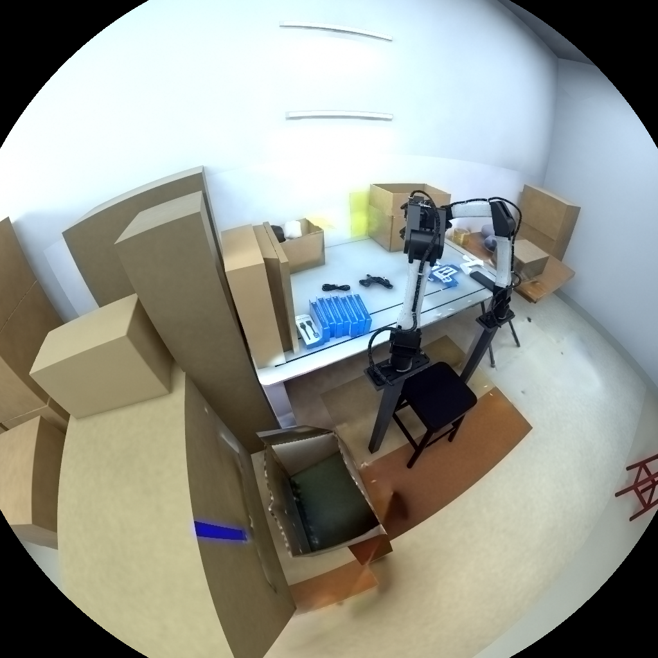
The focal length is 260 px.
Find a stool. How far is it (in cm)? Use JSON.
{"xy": [453, 399], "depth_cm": 100.7}
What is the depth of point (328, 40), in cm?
65.8
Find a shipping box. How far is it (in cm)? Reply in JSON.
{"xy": [120, 362], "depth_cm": 53.2}
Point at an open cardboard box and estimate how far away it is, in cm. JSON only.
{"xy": [303, 455], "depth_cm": 107.5}
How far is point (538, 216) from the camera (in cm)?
172.9
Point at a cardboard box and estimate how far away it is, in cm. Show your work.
Pixel: (263, 329)
Edges: (234, 301), (270, 292)
Apparent size = √((270 − 234)² + (301 − 292)²) = 37 px
Real size ≈ 9.3 cm
Distance = focal length × real size / apparent size = 260 × 9.3 / 37 = 65.4 cm
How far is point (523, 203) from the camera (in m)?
1.823
